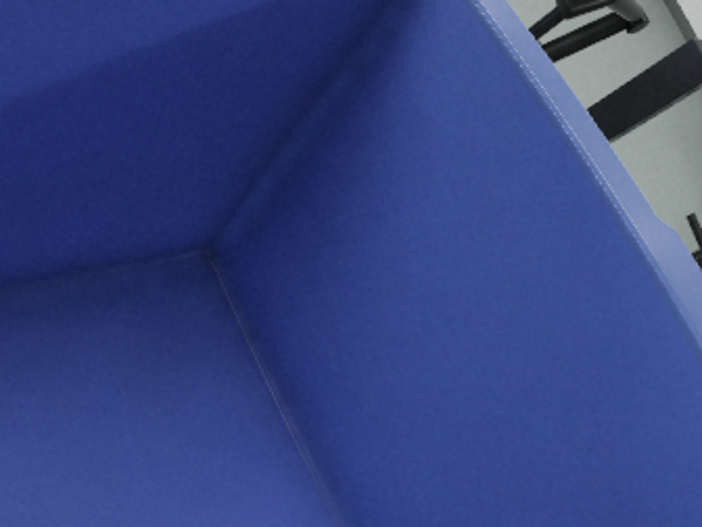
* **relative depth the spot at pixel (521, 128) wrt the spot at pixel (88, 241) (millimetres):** -63
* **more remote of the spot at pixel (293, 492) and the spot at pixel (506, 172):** spot at pixel (293, 492)
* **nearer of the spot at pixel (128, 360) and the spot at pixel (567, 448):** spot at pixel (567, 448)
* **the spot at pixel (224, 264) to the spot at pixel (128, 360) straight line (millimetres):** 61
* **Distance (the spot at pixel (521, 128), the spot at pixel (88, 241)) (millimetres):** 155
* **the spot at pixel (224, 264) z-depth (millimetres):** 280
